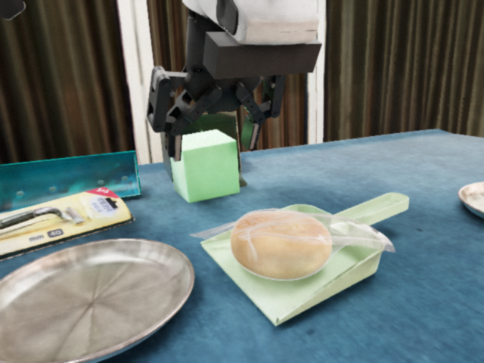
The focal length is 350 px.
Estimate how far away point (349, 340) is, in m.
0.20
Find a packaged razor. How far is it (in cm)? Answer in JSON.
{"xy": [72, 216], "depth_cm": 37.4}
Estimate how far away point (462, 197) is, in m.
0.39
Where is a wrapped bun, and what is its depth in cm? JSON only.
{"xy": [298, 234], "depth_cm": 22.0}
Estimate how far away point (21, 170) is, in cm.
42.2
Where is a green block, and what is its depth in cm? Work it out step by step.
Location: (200, 162)
Edges: (171, 170), (237, 161)
Size in the image = √((237 - 171)² + (170 - 161)²) = 67 px
Actual size ≈ 8.9 cm
Distance = focal length × actual size / size in the image = 350 × 8.9 / 67 = 46.5 cm
